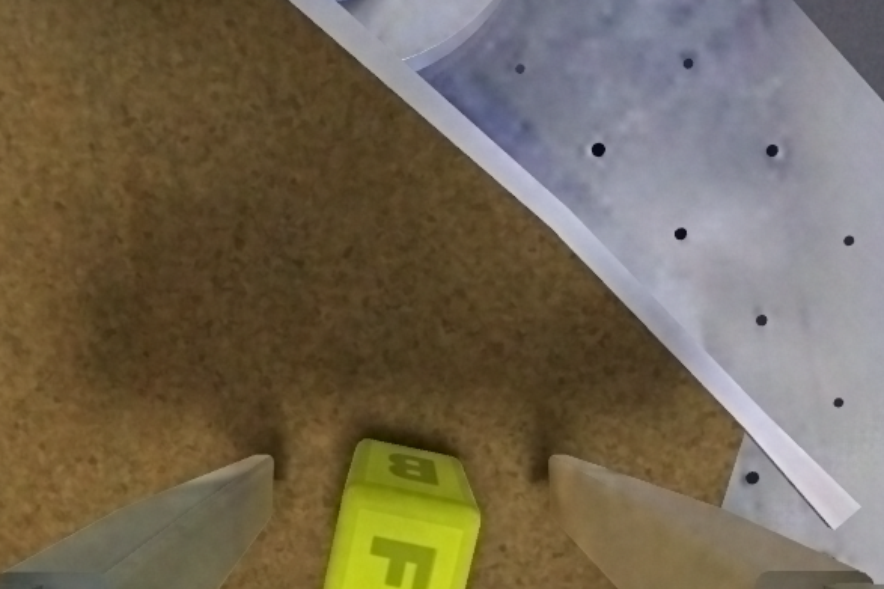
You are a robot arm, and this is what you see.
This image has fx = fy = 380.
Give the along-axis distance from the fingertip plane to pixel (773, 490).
23.0 cm.
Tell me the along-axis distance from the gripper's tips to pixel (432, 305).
0.5 cm.
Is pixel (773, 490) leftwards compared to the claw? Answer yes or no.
No.
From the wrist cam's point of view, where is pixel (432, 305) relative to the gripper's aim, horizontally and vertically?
0.7 cm to the right; 5.3 cm up.
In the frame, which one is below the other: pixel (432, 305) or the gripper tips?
The gripper tips.
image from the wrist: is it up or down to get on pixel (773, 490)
Down.
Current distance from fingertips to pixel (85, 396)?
10.9 cm.
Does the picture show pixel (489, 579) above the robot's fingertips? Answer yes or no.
No.
